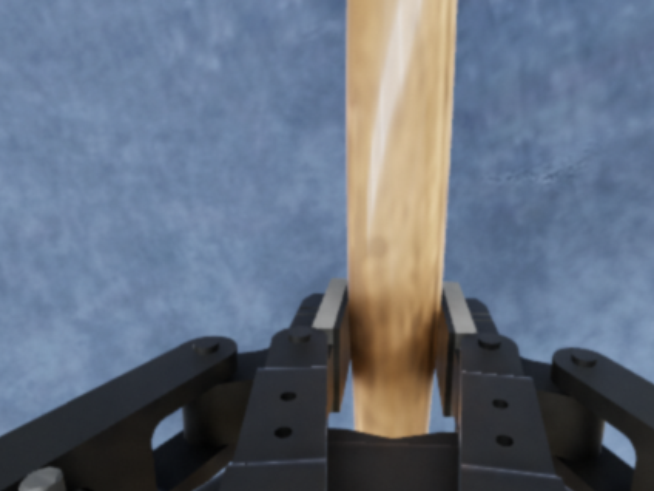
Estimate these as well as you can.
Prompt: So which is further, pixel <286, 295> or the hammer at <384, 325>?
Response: pixel <286, 295>

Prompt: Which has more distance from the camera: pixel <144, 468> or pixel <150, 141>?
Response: pixel <150, 141>

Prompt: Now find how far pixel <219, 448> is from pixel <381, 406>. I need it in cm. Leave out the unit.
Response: 4.5

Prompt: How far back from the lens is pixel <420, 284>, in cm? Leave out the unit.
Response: 12.5

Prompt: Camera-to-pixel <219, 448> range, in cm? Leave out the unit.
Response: 11.0

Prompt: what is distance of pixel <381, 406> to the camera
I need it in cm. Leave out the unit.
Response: 13.7

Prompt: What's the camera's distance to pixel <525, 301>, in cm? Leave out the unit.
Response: 20.7

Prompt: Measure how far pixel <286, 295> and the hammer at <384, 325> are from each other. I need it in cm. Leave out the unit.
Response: 9.3

